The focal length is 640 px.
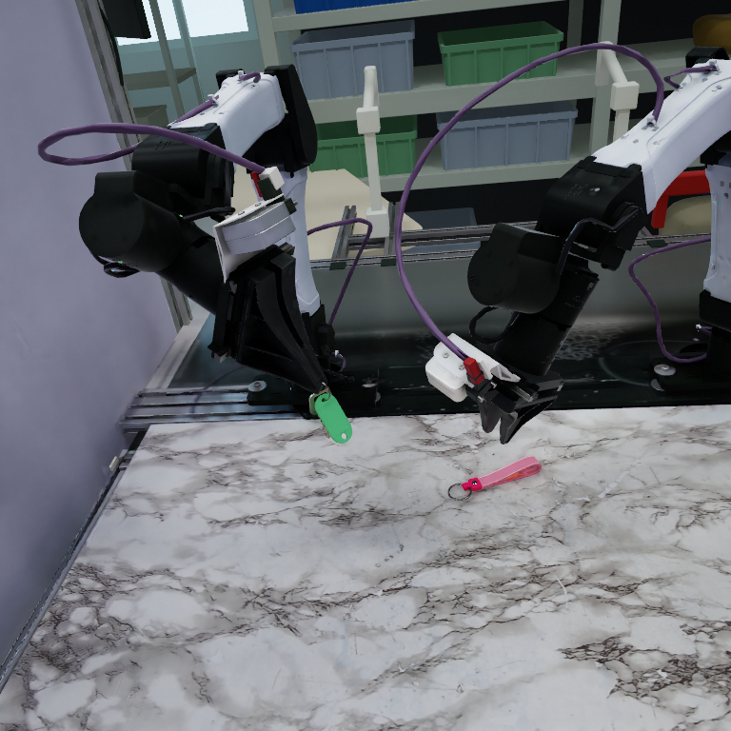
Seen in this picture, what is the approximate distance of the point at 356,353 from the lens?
3.631 ft

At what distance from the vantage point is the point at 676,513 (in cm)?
74.4

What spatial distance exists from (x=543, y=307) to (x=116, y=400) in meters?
0.715

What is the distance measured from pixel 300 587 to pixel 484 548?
212 mm

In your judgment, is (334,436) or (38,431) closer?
(334,436)

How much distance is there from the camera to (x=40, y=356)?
82.4 cm

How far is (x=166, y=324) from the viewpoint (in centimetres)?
121.8

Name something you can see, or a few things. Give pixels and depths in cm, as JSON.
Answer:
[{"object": "pink keyring", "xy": [525, 470], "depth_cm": 82.5}, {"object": "green key tag", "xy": [338, 423], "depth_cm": 58.7}]

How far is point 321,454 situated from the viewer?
0.897 meters

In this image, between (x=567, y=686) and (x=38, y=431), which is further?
(x=38, y=431)

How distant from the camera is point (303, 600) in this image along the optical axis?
69.8 centimetres

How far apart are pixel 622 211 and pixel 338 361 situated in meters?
0.615

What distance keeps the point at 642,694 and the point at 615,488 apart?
0.261 m

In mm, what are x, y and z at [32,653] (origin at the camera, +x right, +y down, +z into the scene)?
(-351, 304, 678)

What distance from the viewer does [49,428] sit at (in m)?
0.834

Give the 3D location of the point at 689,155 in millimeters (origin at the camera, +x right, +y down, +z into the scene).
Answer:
(308, -199, 609)

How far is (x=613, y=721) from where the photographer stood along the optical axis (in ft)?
1.834

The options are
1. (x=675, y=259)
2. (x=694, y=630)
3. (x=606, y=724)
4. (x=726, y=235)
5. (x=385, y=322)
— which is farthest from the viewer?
(x=675, y=259)
